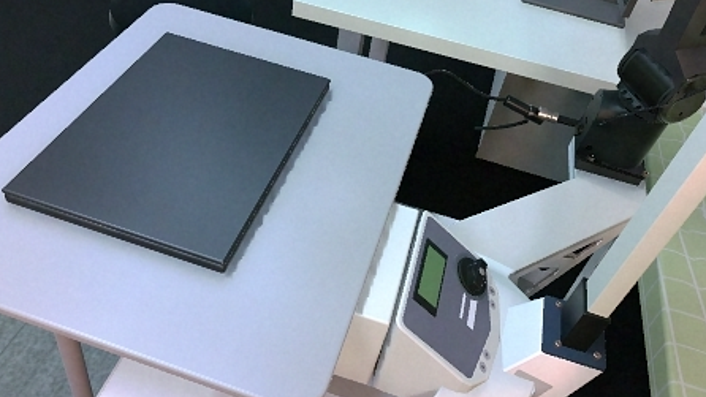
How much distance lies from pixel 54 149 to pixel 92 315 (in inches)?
7.86

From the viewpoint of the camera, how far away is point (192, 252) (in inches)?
22.31

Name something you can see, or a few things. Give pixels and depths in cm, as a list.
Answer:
- laptop [217,138]: 67.7 cm

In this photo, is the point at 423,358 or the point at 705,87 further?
the point at 705,87

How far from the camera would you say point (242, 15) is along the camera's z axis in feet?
4.983

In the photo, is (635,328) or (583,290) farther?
(635,328)

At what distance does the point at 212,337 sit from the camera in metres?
0.531

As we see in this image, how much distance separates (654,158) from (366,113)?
0.440 metres

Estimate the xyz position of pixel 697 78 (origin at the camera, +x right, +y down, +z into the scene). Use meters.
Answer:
(0.388, -0.136, 0.694)

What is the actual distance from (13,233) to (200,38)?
379mm

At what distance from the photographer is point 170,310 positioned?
1.783 feet

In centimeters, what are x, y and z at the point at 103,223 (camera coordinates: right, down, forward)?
(-23.2, 2.3, 57.6)

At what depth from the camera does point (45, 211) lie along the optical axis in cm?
58.8

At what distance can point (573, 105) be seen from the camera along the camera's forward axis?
178.4cm

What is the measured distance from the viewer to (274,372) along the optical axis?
1.696 feet

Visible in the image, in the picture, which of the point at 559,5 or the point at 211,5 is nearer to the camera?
the point at 559,5

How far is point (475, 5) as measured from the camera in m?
1.151

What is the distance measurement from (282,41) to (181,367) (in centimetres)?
50.5
